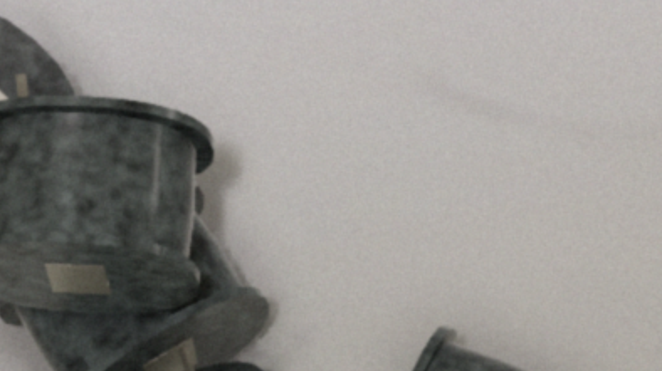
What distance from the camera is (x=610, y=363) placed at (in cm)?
60.5

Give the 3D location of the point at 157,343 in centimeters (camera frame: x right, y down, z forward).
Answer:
(-2.4, 2.2, 58.2)

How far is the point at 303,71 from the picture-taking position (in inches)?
24.54

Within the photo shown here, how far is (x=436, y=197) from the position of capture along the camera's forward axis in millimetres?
615

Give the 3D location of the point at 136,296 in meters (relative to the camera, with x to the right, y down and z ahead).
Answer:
(-0.027, 0.015, 0.572)

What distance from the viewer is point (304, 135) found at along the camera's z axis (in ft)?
2.033

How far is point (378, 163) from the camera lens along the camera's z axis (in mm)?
618

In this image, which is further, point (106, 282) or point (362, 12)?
point (362, 12)

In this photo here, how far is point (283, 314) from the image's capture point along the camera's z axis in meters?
0.610

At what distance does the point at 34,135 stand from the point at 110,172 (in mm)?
12

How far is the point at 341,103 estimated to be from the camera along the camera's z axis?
62.1 cm

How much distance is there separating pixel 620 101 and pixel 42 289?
9.9 centimetres

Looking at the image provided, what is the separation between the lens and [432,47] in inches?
24.56

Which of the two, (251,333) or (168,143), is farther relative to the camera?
(251,333)

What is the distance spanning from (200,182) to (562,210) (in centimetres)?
5.3

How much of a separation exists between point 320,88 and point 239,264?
1.19 inches

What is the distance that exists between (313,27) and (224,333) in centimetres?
5.6

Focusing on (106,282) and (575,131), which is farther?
(575,131)

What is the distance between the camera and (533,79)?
621 millimetres

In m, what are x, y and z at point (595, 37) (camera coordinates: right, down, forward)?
(0.039, -0.022, 0.624)

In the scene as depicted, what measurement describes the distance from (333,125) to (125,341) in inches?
2.26
